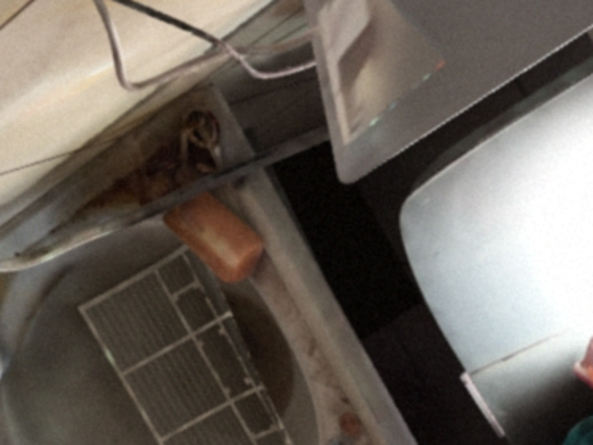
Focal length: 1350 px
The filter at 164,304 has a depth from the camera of 166 centimeters.
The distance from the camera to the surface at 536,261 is 116 centimeters.
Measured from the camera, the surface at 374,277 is 232 centimeters away.
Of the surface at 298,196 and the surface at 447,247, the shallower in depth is the surface at 447,247.
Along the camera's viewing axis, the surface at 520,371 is 121 centimeters out.
